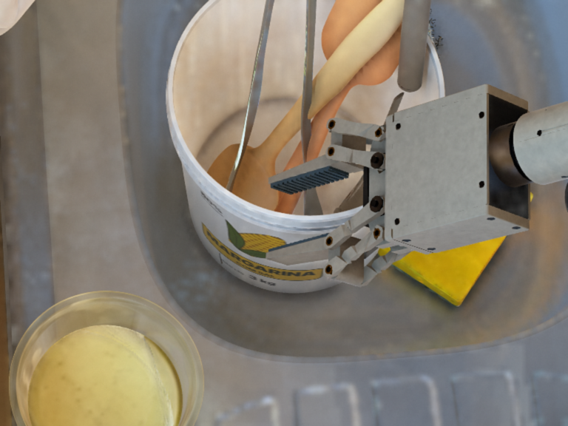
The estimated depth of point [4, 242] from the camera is 1.32 meters.
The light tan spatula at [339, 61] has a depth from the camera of 1.37 meters.
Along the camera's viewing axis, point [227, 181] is 1.47 meters out.
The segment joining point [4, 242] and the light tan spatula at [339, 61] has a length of 0.26 meters.
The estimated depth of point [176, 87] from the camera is 1.36 meters.
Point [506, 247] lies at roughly 1.51 meters from the camera.
